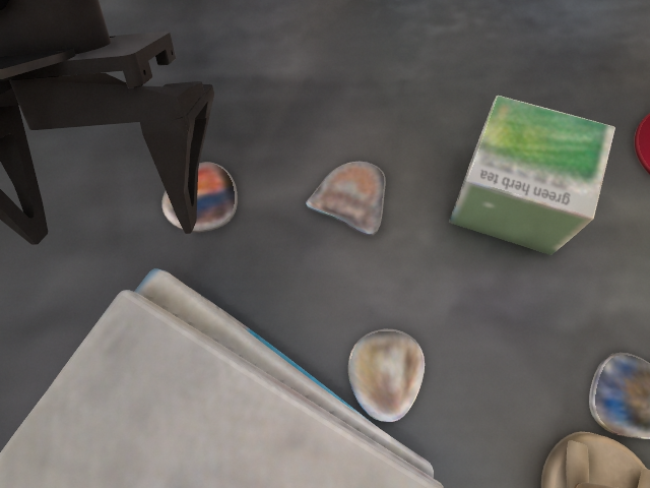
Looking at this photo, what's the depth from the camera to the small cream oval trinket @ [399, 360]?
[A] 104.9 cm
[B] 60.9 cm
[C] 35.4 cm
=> C
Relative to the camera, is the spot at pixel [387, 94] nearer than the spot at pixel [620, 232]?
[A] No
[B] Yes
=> A
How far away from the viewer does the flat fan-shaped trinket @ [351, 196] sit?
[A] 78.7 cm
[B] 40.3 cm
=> B
